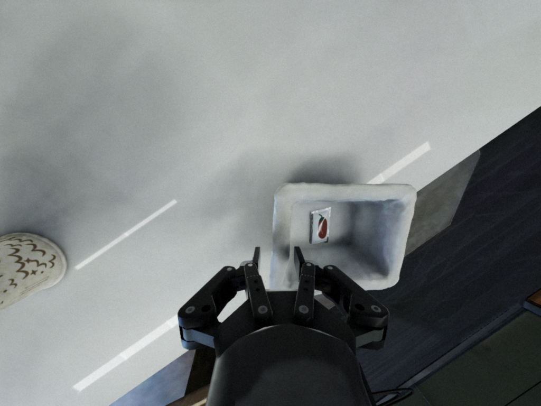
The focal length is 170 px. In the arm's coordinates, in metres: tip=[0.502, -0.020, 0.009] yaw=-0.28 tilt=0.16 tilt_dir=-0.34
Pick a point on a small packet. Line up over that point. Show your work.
Small packet: at (323, 217)
Where the gripper would land: (273, 244)
Offset right in the picture ≈ 0.090 m
Offset up in the picture ≈ 0.019 m
Picture right, in the arm's axes = (cos(yaw), sin(yaw)) = (cos(-0.28), sin(-0.28)) = (0.961, -0.276)
Picture up, in the arm's axes = (-sin(yaw), cos(yaw)) = (0.276, 0.961)
Move = offset right × picture right + offset up × picture up = 0.090 × (0.961, -0.276) + 0.019 × (0.276, 0.961) = (0.092, -0.007) m
New position = tip + move = (0.502, -0.020) + (0.092, -0.007) = (0.594, -0.027) m
Distance to move = √(0.092² + (-0.007)²) = 0.092 m
Lined up before moving (within 0.02 m)? 0.092 ≥ 0.02, so no
